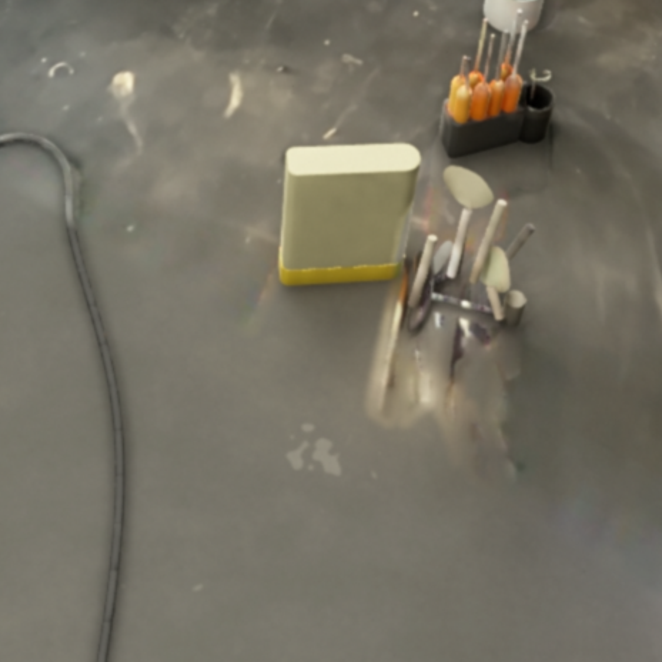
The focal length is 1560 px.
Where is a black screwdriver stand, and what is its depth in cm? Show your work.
Location: (532, 129)
Opposite edges: (439, 129), (553, 108)
Apparent size = √((553 − 439)² + (129 − 108)²) = 116 px
Physical size ≈ 9.4 cm
Distance = focal length × physical size / apparent size = 1560 × 9.4 / 116 = 126.4 cm
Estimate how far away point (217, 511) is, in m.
1.066
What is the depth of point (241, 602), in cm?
103.0
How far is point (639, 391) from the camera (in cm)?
116.8
